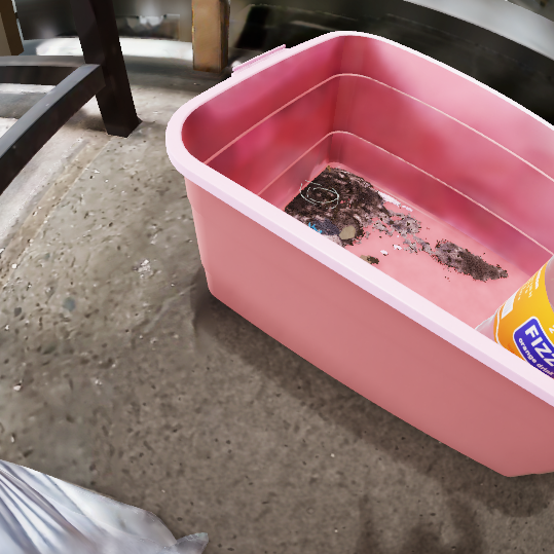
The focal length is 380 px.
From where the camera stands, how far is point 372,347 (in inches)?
10.73

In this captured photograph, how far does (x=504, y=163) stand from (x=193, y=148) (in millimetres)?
371

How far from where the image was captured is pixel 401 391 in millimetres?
299

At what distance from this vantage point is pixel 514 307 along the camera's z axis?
0.293 metres

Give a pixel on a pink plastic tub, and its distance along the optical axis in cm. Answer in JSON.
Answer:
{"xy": [446, 126], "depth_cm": 41.8}

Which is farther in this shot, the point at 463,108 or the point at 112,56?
the point at 112,56

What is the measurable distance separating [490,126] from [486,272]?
0.200 meters

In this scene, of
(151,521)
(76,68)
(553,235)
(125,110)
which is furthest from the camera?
(125,110)

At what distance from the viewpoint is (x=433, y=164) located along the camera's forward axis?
1.531ft

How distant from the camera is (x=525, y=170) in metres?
0.384

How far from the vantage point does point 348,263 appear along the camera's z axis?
20.2 centimetres

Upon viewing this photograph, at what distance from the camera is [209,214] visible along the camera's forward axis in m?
0.277

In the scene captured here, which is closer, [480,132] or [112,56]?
[480,132]

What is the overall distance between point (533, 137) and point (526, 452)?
350 millimetres

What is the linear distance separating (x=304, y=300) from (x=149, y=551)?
265 mm

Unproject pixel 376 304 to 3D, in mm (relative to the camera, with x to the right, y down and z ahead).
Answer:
(61, 17, 225)

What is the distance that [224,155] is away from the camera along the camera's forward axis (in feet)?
1.103

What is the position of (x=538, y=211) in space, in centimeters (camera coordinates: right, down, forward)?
(34.1, -8.6, 40.6)
